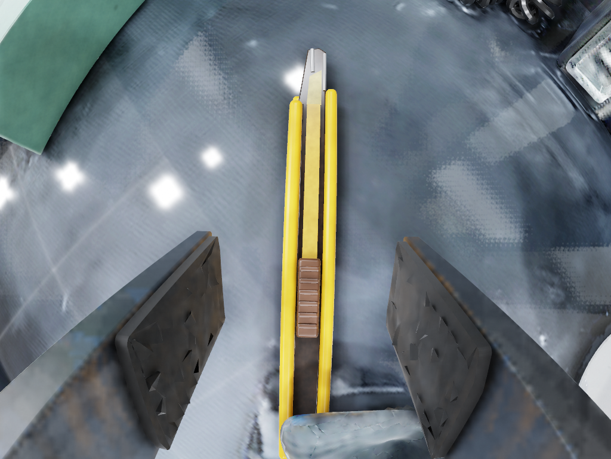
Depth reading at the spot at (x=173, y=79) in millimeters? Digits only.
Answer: 112
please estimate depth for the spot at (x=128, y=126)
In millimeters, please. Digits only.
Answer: 110
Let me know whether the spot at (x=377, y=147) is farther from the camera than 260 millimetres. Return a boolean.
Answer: false
